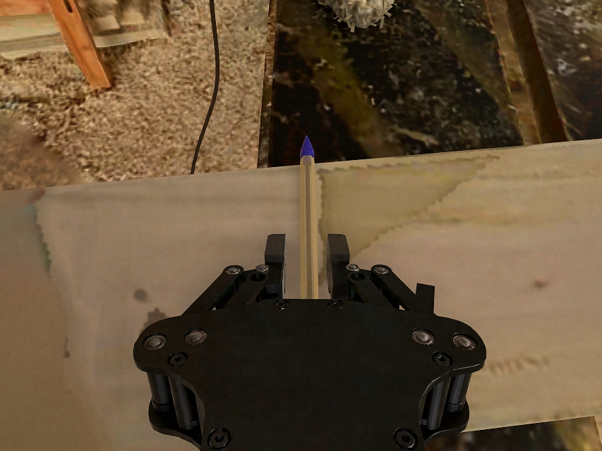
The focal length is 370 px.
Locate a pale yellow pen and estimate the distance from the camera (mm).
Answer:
(309,216), 175 mm

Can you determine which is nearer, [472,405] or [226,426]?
[226,426]

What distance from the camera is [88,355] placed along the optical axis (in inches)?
6.18

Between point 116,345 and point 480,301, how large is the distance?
0.160 metres

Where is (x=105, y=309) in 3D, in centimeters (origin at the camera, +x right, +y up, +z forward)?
(-8.6, -3.7, 16.4)

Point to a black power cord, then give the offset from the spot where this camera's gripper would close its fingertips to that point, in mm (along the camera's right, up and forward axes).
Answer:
[212, 15], offset (-159, 381, 493)

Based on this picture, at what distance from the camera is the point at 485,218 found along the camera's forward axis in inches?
7.16

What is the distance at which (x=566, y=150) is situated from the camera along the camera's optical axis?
19.7 cm

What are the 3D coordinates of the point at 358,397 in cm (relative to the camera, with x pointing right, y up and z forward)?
(1.2, -3.7, 8.1)

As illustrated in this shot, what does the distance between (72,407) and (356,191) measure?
0.507 feet

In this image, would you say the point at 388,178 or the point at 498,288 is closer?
the point at 498,288

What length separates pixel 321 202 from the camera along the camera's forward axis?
185 millimetres

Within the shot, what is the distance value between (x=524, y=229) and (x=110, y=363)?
197 mm

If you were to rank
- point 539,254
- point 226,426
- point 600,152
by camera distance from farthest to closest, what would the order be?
point 600,152
point 539,254
point 226,426

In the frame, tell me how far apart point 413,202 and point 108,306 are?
5.90 inches

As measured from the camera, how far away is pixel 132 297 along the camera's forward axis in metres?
0.166

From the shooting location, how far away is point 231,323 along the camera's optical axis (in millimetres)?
103

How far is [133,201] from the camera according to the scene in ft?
0.605

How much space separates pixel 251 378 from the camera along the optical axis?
86 millimetres
